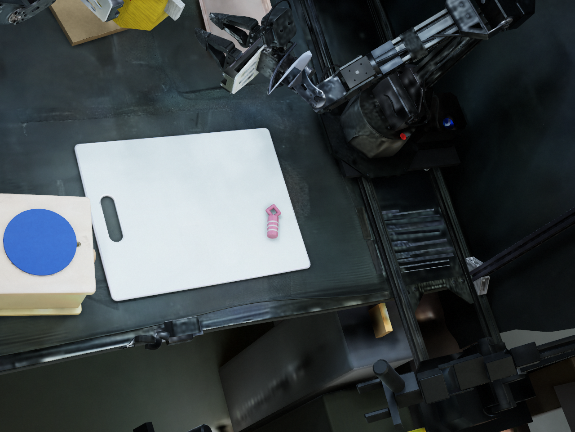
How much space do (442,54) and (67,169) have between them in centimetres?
65.2

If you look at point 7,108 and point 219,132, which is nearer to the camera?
point 7,108

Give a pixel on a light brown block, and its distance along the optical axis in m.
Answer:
(376,317), 1.654 m

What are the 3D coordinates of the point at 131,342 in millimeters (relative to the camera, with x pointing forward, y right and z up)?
(1354, -241, -195)

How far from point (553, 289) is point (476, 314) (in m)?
0.207

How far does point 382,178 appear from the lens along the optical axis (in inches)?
66.44

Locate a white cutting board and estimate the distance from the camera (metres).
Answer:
(170, 198), 1.481 metres

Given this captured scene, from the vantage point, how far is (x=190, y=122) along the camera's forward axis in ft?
5.130

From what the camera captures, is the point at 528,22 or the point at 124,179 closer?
the point at 124,179

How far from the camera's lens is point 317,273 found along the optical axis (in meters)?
1.544

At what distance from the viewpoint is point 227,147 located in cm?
156.7

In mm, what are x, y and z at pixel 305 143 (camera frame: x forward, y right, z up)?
(1647, 34, 136)

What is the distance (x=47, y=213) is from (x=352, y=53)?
777 millimetres

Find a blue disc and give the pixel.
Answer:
[51,245]

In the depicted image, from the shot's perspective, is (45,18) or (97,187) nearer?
(97,187)

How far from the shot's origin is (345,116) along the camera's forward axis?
164.4 cm

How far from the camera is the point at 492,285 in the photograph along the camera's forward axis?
1.669 metres

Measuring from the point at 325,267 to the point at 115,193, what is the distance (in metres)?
0.388

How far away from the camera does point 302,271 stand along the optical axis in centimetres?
153.3

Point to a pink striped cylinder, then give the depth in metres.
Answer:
[274,230], 1.515 metres

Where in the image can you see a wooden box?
(30, 300)

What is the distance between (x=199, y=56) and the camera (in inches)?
64.12
